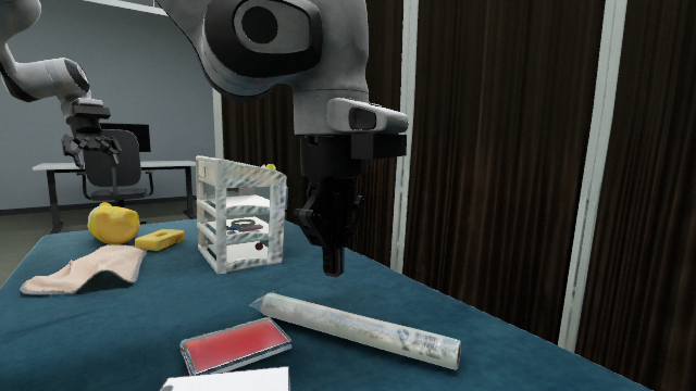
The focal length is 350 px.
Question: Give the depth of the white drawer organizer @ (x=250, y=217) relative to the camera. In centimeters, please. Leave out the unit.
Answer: 77.5

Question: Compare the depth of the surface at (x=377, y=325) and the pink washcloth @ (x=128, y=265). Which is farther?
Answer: pink washcloth @ (x=128, y=265)

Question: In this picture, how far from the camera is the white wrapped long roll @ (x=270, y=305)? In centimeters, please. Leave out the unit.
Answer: 54.1

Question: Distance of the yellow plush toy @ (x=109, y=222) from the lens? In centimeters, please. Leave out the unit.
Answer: 90.9

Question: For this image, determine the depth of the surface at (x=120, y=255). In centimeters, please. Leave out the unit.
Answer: 77.7

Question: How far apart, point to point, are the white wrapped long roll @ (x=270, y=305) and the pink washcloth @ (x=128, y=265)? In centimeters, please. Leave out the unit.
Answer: 42.0

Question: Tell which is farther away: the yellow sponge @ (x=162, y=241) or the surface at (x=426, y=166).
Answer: surface at (x=426, y=166)

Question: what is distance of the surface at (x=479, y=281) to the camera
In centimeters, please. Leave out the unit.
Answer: 95.9

